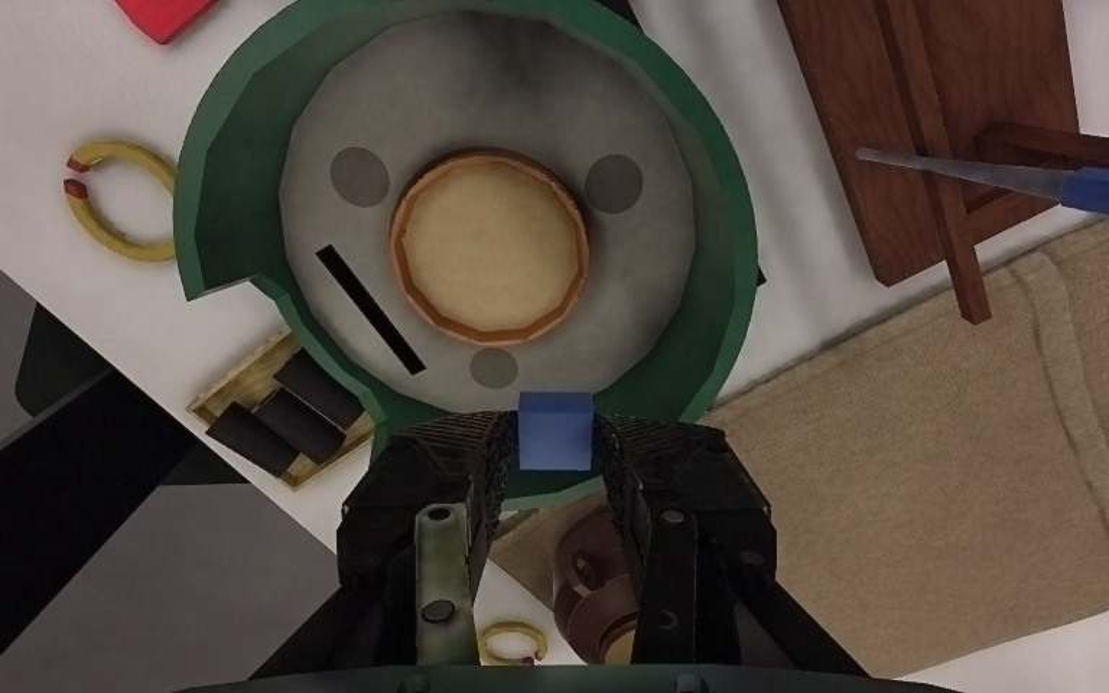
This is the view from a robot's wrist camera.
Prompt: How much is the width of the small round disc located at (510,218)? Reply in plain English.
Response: Just about 7.6 cm.

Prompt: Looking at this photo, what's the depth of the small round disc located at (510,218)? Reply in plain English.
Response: Roughly 20.1 cm.

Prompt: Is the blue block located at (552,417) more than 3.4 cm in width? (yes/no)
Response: No

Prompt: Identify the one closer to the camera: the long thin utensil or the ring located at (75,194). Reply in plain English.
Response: I'd say the long thin utensil.

